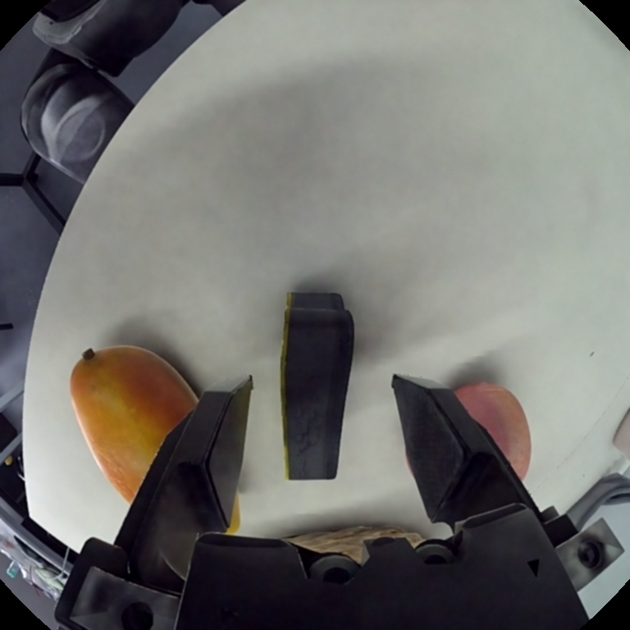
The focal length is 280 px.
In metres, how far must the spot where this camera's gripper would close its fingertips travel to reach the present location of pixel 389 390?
0.043

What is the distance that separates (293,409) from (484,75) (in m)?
0.167

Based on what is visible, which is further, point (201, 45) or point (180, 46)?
point (180, 46)

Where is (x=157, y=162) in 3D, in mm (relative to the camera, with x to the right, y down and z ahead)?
(-62, -60, 89)

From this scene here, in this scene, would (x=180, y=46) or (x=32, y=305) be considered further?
(x=32, y=305)

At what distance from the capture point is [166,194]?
0.093 meters

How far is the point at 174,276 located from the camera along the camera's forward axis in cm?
10.3

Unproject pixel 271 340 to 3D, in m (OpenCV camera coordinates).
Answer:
(-0.018, 0.010, 0.114)

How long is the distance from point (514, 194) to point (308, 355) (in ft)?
0.385

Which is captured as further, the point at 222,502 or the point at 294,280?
the point at 294,280

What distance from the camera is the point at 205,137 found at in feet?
0.288

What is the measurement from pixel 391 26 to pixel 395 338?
142 mm

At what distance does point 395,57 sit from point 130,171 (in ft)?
0.395

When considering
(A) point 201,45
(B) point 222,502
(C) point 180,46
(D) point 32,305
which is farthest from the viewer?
(D) point 32,305

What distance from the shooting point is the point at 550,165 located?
0.311 ft

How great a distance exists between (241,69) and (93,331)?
0.440 ft

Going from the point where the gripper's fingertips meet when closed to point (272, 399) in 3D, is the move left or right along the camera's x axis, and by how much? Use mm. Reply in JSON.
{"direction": "left", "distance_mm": 20}

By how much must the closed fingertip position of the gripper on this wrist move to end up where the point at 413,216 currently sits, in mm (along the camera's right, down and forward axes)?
(37, -63, 2)

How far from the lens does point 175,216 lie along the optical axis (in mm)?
96

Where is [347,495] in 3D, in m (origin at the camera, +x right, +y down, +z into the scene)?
(0.020, 0.109, 0.147)

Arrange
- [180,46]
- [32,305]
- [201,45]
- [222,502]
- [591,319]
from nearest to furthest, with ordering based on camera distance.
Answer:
1. [222,502]
2. [201,45]
3. [591,319]
4. [180,46]
5. [32,305]

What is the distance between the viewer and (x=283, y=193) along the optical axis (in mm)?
97

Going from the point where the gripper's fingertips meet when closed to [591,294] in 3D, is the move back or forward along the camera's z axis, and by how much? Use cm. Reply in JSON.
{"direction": "forward", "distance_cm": 1.8}

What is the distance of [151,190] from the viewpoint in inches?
3.63

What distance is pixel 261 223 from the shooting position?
0.100m

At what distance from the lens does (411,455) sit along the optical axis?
75 millimetres

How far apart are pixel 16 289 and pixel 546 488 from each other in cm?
179.0
